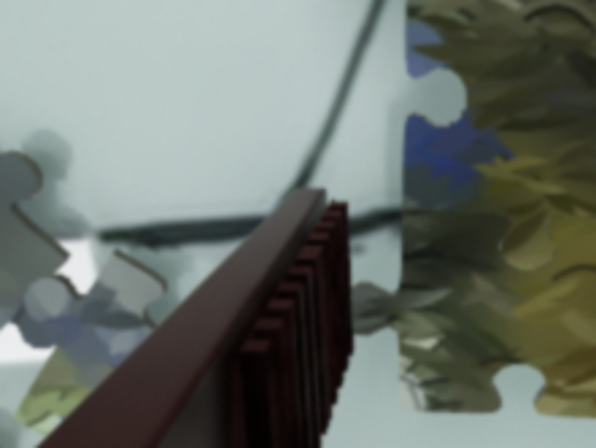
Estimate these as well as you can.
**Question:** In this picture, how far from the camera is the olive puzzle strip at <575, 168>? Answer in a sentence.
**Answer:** The camera sees the olive puzzle strip at <575, 168> at a depth of 9.7 centimetres.

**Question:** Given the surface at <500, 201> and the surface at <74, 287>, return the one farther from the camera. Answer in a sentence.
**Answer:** Given the surface at <500, 201> and the surface at <74, 287>, the farther one from the lens is the surface at <74, 287>.

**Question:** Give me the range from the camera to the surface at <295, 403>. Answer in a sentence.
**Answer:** Judging by eye, the surface at <295, 403> is 7.9 centimetres from the camera.

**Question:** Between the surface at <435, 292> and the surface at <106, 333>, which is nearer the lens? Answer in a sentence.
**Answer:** Weighing the surface at <106, 333> against the surface at <435, 292> for camera distance, the nearer is the surface at <435, 292>.

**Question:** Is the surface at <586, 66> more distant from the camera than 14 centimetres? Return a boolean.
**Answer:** False

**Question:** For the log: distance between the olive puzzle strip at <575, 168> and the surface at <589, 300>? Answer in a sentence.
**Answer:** The 3D distance between the olive puzzle strip at <575, 168> and the surface at <589, 300> comes to 1.7 centimetres.

